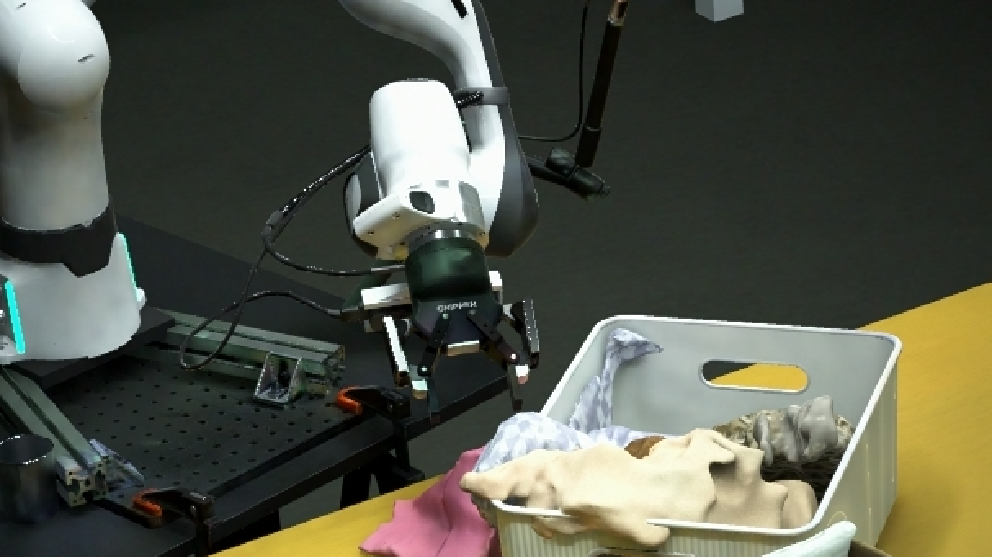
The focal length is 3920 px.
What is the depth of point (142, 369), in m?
4.007
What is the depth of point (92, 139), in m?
3.859
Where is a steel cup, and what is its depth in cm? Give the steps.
Position in the image: (33, 463)
Endpoints: (21, 434), (29, 524)
Span in pixels = sqrt((29 - 21)^2 + (524 - 434)^2) = 90 px
Real span: about 8.9 cm
Distance = focal length * real span / span in pixels = 3920 * 8.9 / 90 = 387.6 cm
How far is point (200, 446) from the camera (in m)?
3.842
